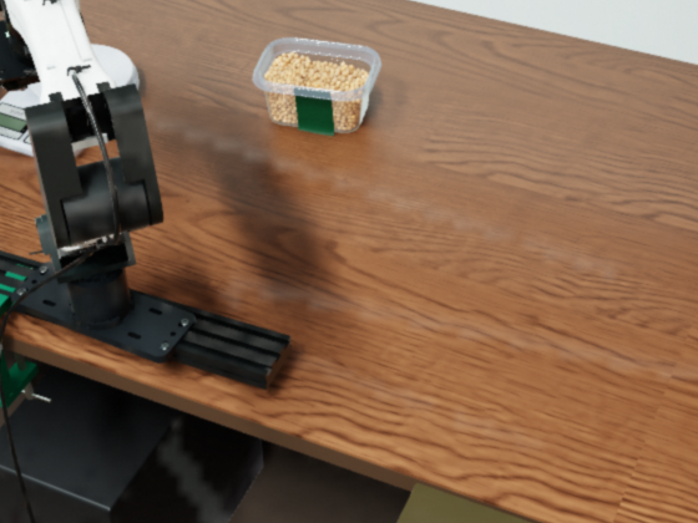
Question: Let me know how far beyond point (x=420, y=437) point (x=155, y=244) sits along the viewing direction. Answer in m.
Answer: Approx. 0.22 m

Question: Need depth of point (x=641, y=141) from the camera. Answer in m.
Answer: Approx. 1.68 m

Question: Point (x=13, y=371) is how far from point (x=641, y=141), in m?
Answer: Approx. 0.82 m

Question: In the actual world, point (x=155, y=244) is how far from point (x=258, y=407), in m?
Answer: Approx. 0.29 m

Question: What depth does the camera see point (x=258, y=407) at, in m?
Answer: Approx. 1.36 m

